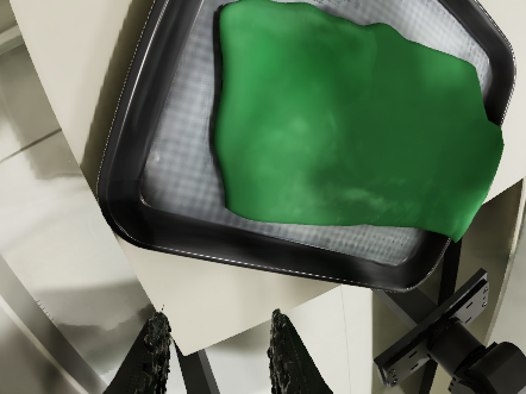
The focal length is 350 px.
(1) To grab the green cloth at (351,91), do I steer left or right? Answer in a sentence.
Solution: It's right for the green cloth.
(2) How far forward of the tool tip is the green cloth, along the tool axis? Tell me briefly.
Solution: Still 0.110 m.
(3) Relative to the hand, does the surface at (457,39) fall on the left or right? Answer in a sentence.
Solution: I'm going with right.
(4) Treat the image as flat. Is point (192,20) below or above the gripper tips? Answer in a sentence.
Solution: Point (192,20) appears above the gripper tips in the image.
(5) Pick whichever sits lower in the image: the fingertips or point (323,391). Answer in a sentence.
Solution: Point (323,391) is lower in the image.
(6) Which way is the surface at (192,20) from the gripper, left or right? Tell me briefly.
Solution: The surface at (192,20)? left.
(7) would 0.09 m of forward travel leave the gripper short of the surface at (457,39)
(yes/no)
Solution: Yes.
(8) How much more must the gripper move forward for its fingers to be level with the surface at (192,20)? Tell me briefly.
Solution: 0.103 m ahead.
